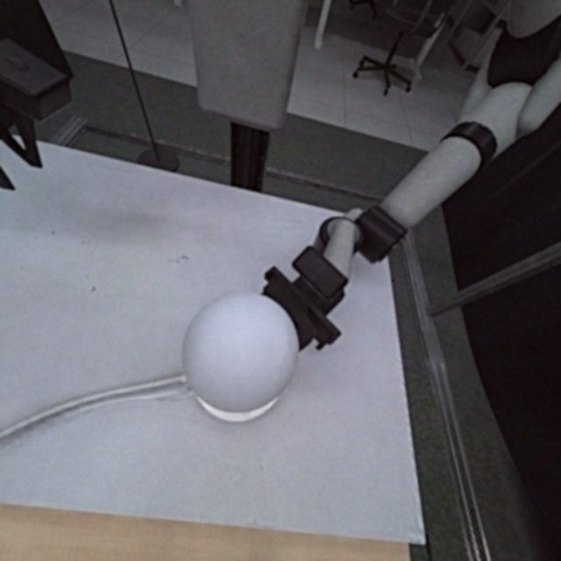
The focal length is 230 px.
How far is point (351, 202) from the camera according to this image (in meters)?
1.495

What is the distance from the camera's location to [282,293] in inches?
9.50

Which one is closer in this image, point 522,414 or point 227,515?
point 227,515

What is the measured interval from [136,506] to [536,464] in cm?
134.1

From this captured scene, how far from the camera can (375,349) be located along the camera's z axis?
37.2 cm

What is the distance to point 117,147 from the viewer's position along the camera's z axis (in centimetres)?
133.9

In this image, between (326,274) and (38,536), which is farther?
(38,536)

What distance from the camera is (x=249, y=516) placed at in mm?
255

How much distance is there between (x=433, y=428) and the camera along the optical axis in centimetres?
94.3

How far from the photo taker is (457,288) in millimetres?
1314

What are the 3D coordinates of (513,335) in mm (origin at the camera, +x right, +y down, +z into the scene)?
(975, 230, 980)

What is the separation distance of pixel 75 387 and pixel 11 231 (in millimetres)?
267

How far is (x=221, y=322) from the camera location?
0.144 meters

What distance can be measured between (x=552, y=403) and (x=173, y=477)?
1.244m

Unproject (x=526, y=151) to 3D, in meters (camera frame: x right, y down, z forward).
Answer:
(1.205, -0.633, 1.146)

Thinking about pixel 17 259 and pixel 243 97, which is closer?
pixel 17 259

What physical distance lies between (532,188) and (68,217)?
1.665 metres
